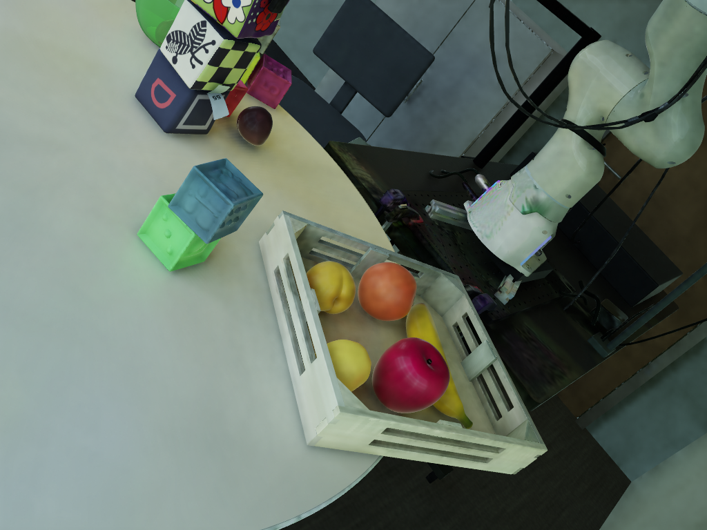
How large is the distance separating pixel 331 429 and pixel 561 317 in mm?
869

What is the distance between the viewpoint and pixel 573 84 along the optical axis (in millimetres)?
1127

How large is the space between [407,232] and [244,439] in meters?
0.662

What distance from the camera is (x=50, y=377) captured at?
505 mm

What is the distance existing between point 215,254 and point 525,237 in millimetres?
648

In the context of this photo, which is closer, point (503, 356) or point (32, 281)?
point (32, 281)

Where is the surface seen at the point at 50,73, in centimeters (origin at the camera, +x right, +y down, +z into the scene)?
(-36.0, -22.8, 79.1)

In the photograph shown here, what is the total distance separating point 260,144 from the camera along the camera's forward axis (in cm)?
96.2

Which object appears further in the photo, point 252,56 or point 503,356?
point 503,356

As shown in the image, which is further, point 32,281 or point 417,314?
point 417,314

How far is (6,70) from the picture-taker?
0.743 meters

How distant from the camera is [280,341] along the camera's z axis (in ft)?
2.287

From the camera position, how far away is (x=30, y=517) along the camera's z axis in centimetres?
42.5

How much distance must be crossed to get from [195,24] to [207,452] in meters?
0.496

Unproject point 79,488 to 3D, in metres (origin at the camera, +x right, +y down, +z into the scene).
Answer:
(-0.188, 0.154, 0.457)

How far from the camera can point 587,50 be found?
110.8 centimetres

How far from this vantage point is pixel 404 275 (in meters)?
0.800
